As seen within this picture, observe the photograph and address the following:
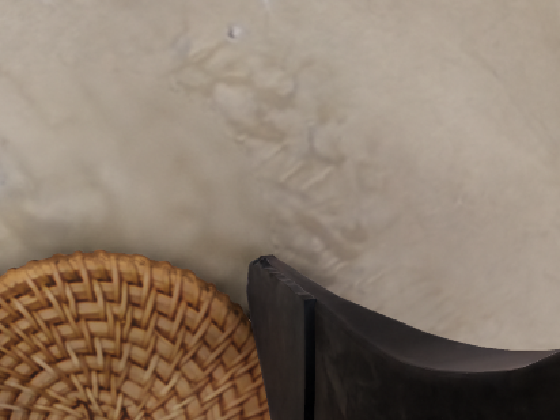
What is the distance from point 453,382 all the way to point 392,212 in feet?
0.327

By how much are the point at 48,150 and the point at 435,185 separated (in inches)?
4.17

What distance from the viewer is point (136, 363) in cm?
14.8

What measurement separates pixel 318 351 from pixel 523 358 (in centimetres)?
4.8

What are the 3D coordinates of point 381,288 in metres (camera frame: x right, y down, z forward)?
(0.029, 0.023, 0.172)

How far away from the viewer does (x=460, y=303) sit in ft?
0.596

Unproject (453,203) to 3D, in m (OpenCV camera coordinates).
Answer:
(0.051, -0.001, 0.174)

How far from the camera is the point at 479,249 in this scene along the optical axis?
180mm

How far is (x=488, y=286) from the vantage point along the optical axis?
7.24 inches

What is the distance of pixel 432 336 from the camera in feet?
0.318

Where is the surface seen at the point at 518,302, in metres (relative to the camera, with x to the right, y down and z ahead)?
(0.079, 0.032, 0.189)

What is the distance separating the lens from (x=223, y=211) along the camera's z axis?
0.507 ft

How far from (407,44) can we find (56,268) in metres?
0.109

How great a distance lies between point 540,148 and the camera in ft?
0.593

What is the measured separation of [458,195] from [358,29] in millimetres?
56

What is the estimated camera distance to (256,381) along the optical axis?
0.159m

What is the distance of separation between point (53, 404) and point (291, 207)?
0.080 m

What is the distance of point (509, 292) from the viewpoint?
0.187 metres
